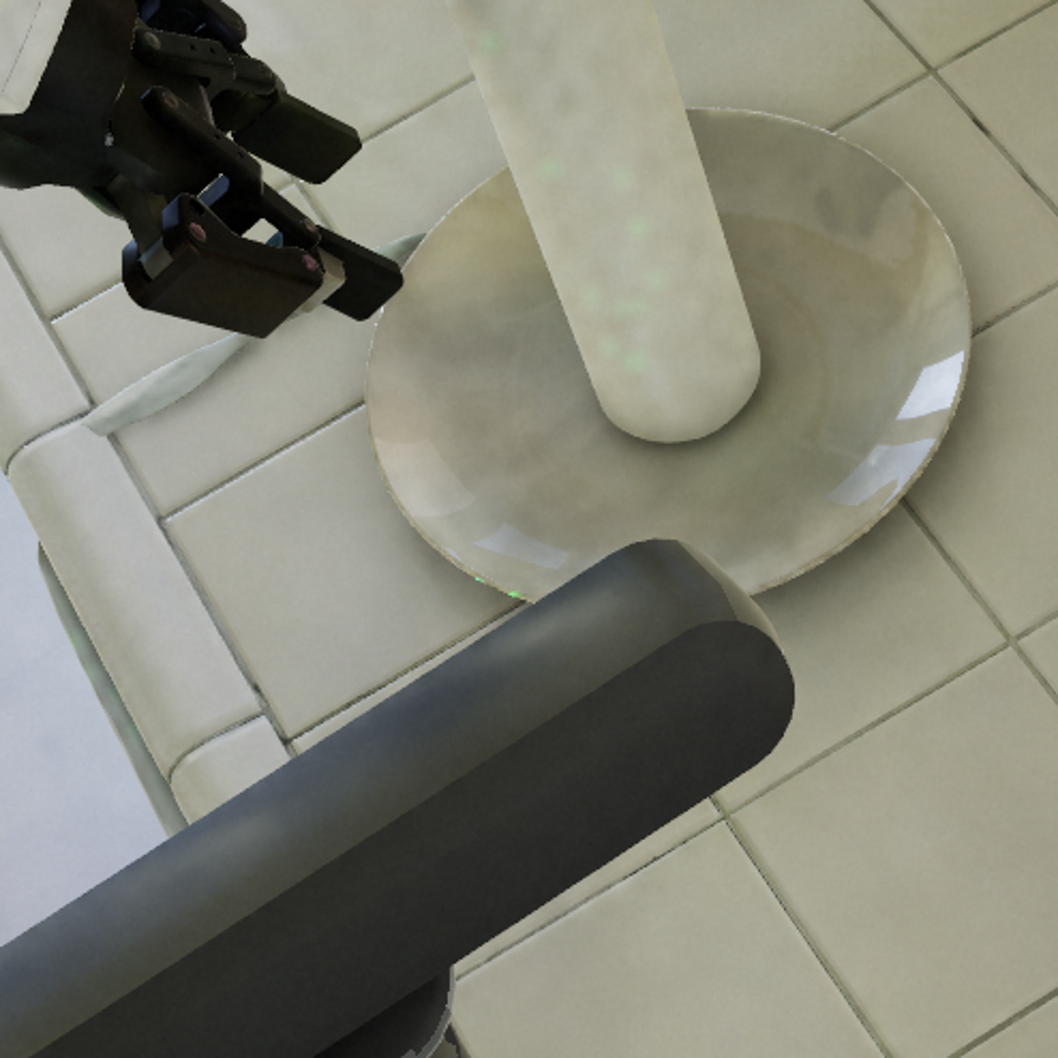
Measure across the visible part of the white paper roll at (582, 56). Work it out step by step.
Real size ≈ 5.9 cm
Edges: (480, 87), (661, 33)
Size in the image = sqrt((661 - 480)^2 + (87 - 33)^2) = 189 px
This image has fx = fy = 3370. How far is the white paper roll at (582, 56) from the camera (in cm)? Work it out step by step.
Distance from the camera = focal length * real size / size in the image = 3370 * 5.9 / 189 = 105.2 cm
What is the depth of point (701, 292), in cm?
113.3
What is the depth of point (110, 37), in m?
0.93
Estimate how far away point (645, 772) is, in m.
0.50
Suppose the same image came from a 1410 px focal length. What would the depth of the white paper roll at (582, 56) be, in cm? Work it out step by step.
Distance from the camera = focal length * real size / size in the image = 1410 * 5.9 / 189 = 44.0 cm
